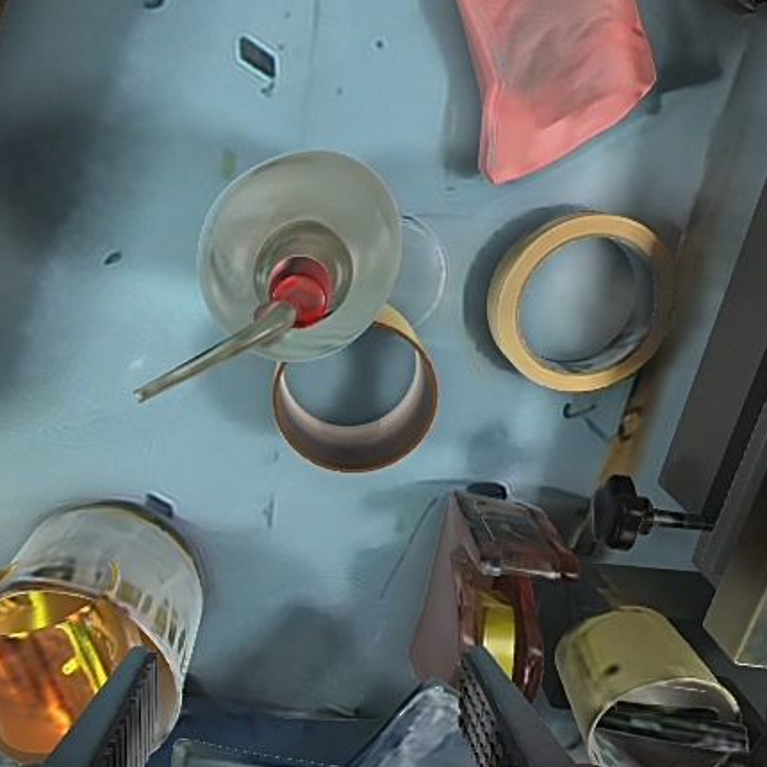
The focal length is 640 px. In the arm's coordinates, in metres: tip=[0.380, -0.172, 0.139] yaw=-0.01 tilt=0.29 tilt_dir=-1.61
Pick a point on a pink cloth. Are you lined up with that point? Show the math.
Pink cloth: pixel (585, 24)
Where the gripper would land: (310, 390)
Error right in the picture ≈ 0.126 m
Error up in the picture ≈ 0.195 m
Picture right, in the arm's axes = (cos(yaw), sin(yaw)) = (cos(-0.01), sin(-0.01)) = (1.000, -0.010)
Picture up, in the arm's axes = (-sin(yaw), cos(yaw)) = (0.010, 1.000)
Move = error right × picture right + error up × picture up = 0.126 × (1.000, -0.010) + 0.195 × (0.010, 1.000) = (0.128, 0.194) m
Target = tip + move = (0.380, -0.172) + (0.128, 0.194) = (0.508, 0.022) m
Length of the move = √(0.128² + 0.194²) = 0.232 m
Lined up (within 0.02 m)? 0.232 ≥ 0.02, so no
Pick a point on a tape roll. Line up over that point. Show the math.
Tape roll: pixel (411, 414)
Where the gripper would land: (310, 390)
Error right in the picture ≈ 0.059 m
Error up in the picture ≈ -0.004 m
Picture right, in the arm's axes = (cos(yaw), sin(yaw)) = (cos(-0.01), sin(-0.01)) = (1.000, -0.010)
Picture up, in the arm's axes = (-sin(yaw), cos(yaw)) = (0.010, 1.000)
Move = error right × picture right + error up × picture up = 0.059 × (1.000, -0.010) + (-0.004) × (0.010, 1.000) = (0.059, -0.005) m
Target = tip + move = (0.380, -0.172) + (0.059, -0.005) = (0.439, -0.177) m
Length of the move = √(0.059² + (-0.005)²) = 0.059 m
Lined up already (within 0.02 m)? 0.059 ≥ 0.02, so no
